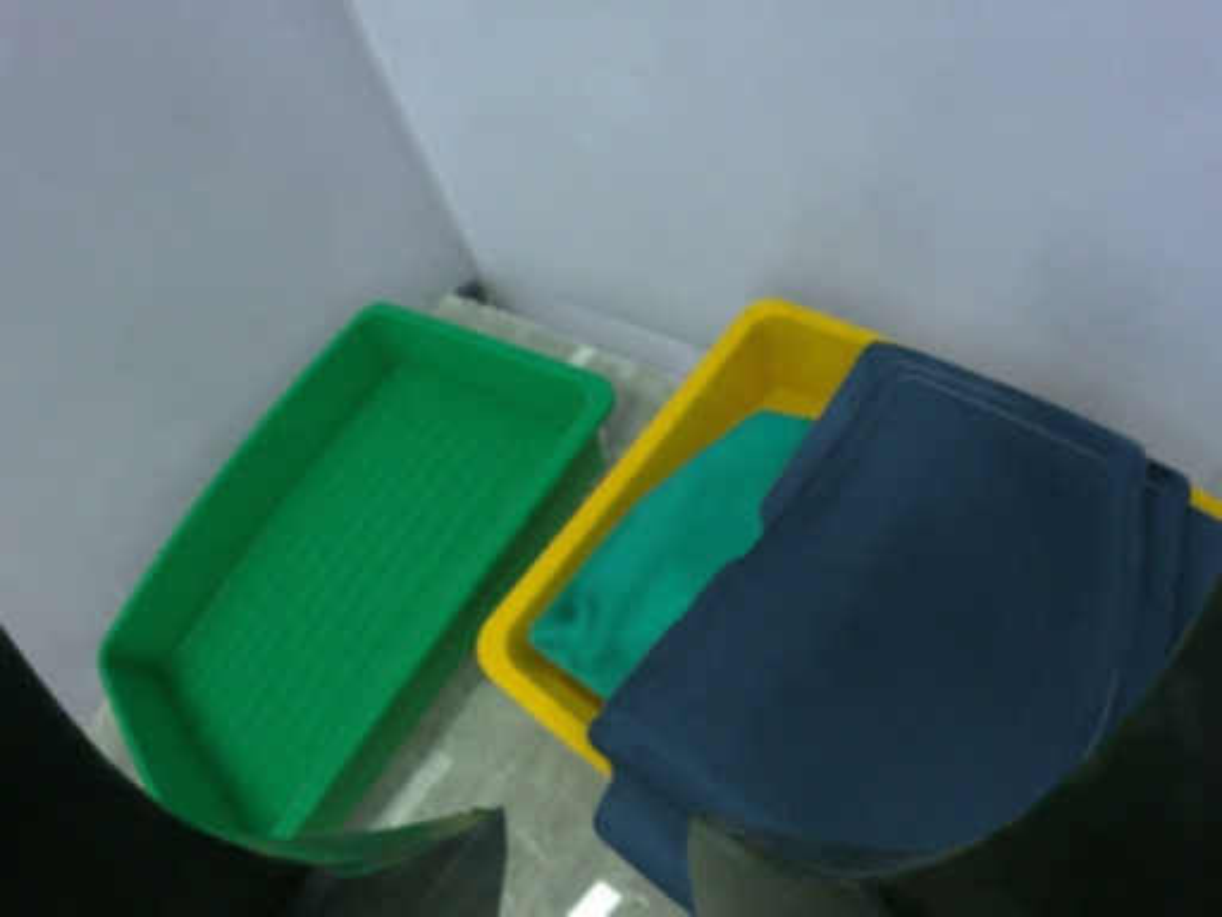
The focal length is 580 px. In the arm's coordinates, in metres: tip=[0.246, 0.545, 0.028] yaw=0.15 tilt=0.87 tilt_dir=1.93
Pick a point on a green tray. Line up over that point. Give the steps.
Green tray: at (476, 447)
Spot straight below the gripper: (682, 807)
Gap right in the image ≈ -0.139 m
Gap up in the image ≈ 0.227 m
Image right, in the arm's axes = (cos(yaw), sin(yaw)) = (cos(0.15), sin(0.15)) = (0.989, 0.149)
Image up, in the arm's axes = (-sin(yaw), cos(yaw)) = (-0.149, 0.989)
Move = gap right × image right + gap up × image up = -0.139 × (0.989, 0.149) + 0.227 × (-0.149, 0.989) = (-0.171, 0.204) m
Goal = tip + move = (0.246, 0.545) + (-0.171, 0.204) = (0.075, 0.749) m
Length of the move = √((-0.171)² + 0.204²) = 0.266 m
Lined up to begin with (within 0.02 m)? 0.266 ≥ 0.02, so no
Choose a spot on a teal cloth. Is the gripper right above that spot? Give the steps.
Teal cloth: at (700, 521)
Spot straight below the gripper: (682, 807)
Gap right in the image ≈ 0.013 m
Gap up in the image ≈ 0.118 m
Image right, in the arm's axes = (cos(yaw), sin(yaw)) = (cos(0.15), sin(0.15)) = (0.989, 0.149)
Image up, in the arm's axes = (-sin(yaw), cos(yaw)) = (-0.149, 0.989)
Move = gap right × image right + gap up × image up = 0.013 × (0.989, 0.149) + 0.118 × (-0.149, 0.989) = (-0.005, 0.119) m
Goal = tip + move = (0.246, 0.545) + (-0.005, 0.119) = (0.241, 0.664) m
Length of the move = √((-0.005)² + 0.119²) = 0.119 m
Lined up (within 0.02 m)? 0.119 ≥ 0.02, so no
